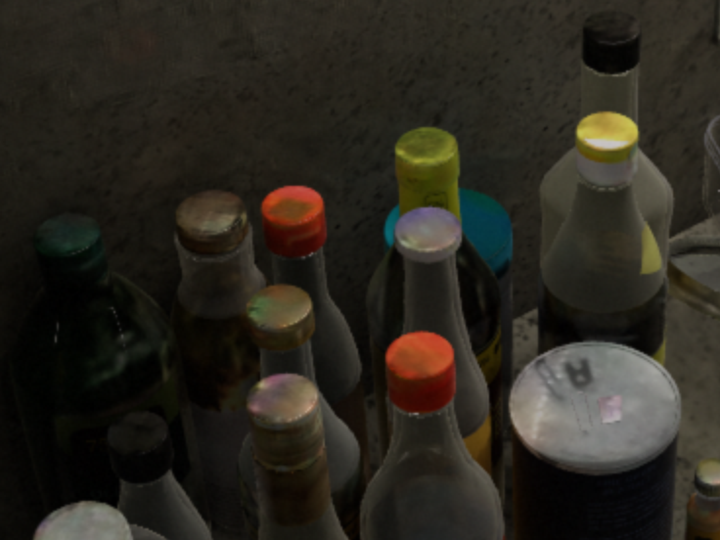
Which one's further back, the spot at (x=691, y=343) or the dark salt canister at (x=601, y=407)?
Looking at the spot at (x=691, y=343) and the dark salt canister at (x=601, y=407), the one further back is the spot at (x=691, y=343).
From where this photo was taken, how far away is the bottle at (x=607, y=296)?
The scene depth at the bottle at (x=607, y=296) is 36.9 inches.
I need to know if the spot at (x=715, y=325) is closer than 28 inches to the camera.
no
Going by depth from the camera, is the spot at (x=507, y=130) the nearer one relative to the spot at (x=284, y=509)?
no
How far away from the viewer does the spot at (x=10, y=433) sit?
From where the picture was taken, the spot at (x=10, y=433) is about 38.6 inches away.
